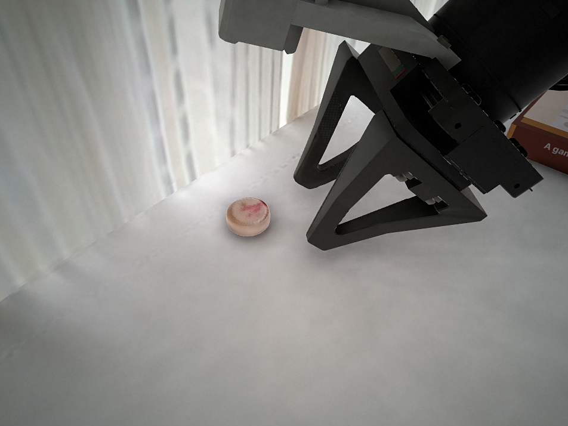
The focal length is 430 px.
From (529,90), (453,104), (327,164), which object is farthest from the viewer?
(327,164)

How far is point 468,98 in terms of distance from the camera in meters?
0.143

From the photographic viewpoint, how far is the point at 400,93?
0.172 metres

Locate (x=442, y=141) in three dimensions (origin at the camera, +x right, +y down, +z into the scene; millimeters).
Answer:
(65, -29, 173)

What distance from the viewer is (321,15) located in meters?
0.153

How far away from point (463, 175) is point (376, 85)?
0.171 ft

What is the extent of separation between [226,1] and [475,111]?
0.095m

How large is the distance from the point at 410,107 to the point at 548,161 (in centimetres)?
18.3

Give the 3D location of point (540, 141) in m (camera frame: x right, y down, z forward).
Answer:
(0.180, -0.050, 0.296)

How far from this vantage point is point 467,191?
19.2cm

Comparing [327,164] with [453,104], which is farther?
[327,164]

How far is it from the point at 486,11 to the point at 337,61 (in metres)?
0.077

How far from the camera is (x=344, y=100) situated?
22.3 centimetres

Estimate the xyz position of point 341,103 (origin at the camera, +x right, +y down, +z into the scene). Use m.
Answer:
(0.030, -0.058, 0.224)

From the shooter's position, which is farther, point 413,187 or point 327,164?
point 327,164

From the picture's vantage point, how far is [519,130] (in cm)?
30.2

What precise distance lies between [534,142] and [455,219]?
156 mm

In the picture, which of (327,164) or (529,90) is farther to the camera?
(327,164)

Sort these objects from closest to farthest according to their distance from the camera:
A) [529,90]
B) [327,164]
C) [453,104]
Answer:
1. [453,104]
2. [529,90]
3. [327,164]

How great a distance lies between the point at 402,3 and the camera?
0.165 m

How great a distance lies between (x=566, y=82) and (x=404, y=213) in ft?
0.304

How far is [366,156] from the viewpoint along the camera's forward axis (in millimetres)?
171

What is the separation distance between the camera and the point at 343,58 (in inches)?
8.44
